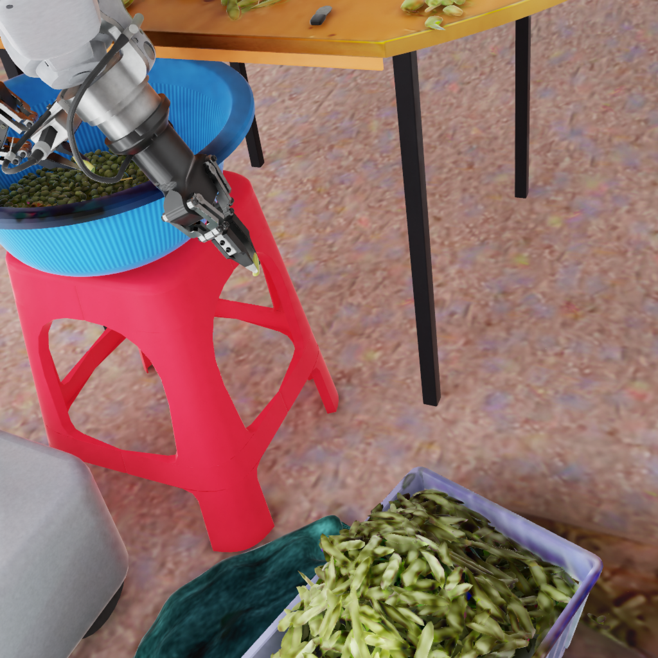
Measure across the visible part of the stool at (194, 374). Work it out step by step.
True size ≈ 42.5 cm
Edge pixels: (45, 430), (312, 331)
Size in pixels = √((312 - 45)² + (430 - 331)²) = 285 px
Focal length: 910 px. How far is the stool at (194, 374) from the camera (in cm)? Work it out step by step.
Depth = focal length × true size / size in pixels = 910 × 42.5 / 285 = 135.7 cm
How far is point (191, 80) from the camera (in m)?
1.225
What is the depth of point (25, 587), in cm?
107.3
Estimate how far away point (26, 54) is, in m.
0.693
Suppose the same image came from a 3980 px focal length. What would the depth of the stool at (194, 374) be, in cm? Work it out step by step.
Depth = focal length × true size / size in pixels = 3980 × 42.5 / 285 = 593.5 cm
